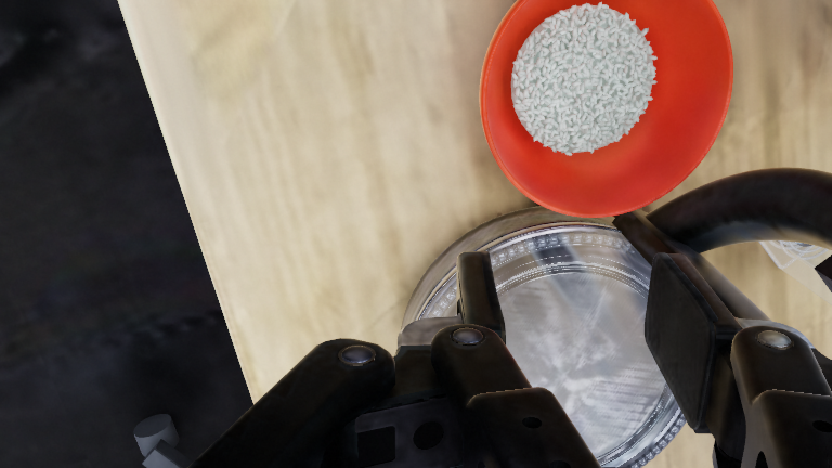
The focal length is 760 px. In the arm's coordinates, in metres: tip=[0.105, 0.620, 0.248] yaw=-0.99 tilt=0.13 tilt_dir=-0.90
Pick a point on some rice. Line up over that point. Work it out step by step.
Rice: at (574, 51)
Where the gripper would land: (437, 105)
Offset right in the picture: about 0.059 m
Offset up in the picture: about 0.028 m
Picture right, in the arm's axes = (cos(yaw), sin(yaw)) = (cos(-0.99), sin(-0.99)) = (0.549, -0.836)
Picture up, in the arm's axes = (-sin(yaw), cos(yaw)) = (0.836, 0.549)
Move = offset right * picture right + offset up * picture up = 0.059 * (0.549, -0.836) + 0.028 * (0.836, 0.549) = (0.056, -0.034) m
Target = tip + move = (0.105, 0.620) + (0.056, -0.034) = (0.161, 0.586) m
Length of the move = sqrt(0.056^2 + (-0.034)^2) = 0.066 m
Lined up before the move (within 0.02 m)? 0.066 >= 0.02, so no
